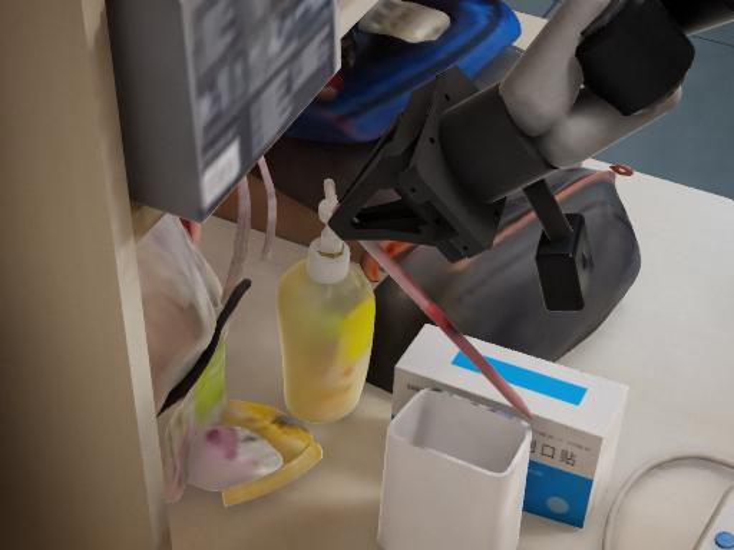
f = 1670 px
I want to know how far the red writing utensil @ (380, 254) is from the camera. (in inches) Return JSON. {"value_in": 38.5}
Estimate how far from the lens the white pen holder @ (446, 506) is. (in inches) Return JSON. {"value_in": 42.2}
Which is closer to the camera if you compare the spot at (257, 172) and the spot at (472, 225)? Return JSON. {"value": "spot at (472, 225)"}
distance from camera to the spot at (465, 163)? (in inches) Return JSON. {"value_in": 35.0}
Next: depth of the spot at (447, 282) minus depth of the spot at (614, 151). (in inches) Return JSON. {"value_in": -62.4}
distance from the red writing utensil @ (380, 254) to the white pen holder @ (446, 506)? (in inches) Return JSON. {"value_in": 7.5}
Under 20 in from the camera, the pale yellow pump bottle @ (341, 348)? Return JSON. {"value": false}
